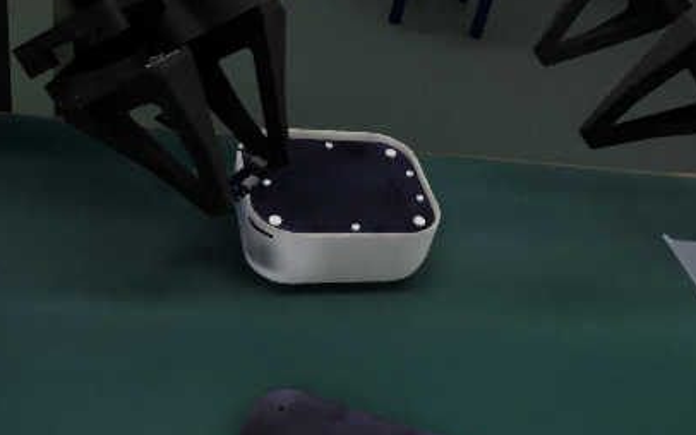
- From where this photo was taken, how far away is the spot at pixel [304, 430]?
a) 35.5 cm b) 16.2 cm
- a
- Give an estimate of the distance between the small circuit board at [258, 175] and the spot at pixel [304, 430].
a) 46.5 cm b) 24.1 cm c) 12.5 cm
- c
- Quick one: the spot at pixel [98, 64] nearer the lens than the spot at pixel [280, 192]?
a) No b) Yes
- b
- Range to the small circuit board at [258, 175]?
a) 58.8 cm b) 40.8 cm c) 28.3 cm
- b
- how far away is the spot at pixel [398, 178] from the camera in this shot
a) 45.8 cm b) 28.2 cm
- a
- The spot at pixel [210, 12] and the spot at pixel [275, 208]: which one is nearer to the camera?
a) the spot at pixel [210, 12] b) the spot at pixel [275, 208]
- a
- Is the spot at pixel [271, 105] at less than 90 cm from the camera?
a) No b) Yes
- b
